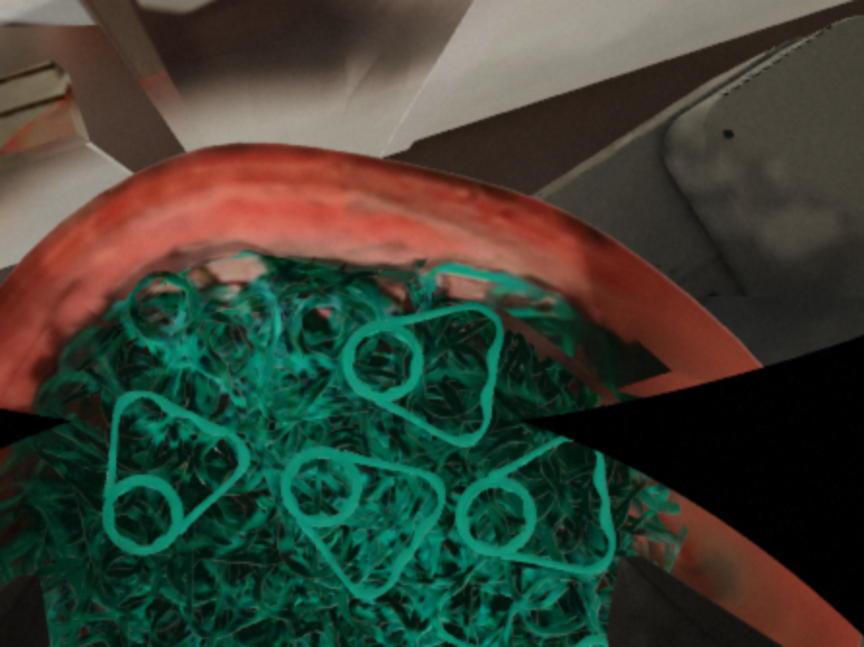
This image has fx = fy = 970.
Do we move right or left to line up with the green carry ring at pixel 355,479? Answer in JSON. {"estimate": "right"}
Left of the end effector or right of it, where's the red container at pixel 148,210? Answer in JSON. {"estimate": "left"}
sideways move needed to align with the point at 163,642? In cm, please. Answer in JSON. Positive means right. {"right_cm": -6.6}
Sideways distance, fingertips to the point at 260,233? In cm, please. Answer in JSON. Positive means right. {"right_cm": -1.9}
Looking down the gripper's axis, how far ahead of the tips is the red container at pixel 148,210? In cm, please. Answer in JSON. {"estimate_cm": 26.0}
